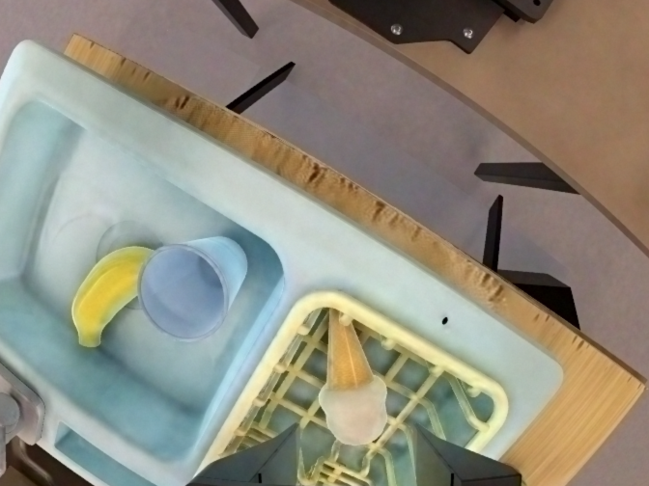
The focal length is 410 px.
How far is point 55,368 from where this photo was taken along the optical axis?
23.6 centimetres

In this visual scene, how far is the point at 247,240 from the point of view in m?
0.255

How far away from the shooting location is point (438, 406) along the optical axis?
0.854 ft

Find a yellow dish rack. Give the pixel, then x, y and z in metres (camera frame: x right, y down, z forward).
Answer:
(426, 349), at (0.049, 0.052, 0.192)

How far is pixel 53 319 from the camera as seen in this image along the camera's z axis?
0.271m

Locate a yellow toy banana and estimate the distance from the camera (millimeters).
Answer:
[107,293], 242 millimeters

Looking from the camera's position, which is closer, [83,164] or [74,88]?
[74,88]

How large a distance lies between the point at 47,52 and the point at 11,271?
174 mm

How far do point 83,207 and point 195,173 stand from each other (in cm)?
13.0

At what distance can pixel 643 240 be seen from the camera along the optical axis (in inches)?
11.25

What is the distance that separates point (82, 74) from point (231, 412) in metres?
0.202

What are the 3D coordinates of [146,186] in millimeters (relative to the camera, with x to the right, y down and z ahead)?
(-118, -38, 254)

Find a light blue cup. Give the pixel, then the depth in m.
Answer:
[196,285], 0.248 m

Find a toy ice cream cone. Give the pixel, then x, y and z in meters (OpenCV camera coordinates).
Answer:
(362,390), at (0.021, 0.083, 0.221)

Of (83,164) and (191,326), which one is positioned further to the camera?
(83,164)

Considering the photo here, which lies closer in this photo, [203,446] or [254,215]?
[254,215]

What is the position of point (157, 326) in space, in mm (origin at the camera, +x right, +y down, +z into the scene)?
(-86, 42, 197)

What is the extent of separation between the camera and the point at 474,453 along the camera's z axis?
12.8cm

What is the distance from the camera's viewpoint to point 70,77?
0.186m

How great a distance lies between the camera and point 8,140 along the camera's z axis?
0.203 metres

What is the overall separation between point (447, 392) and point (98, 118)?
10.77 inches
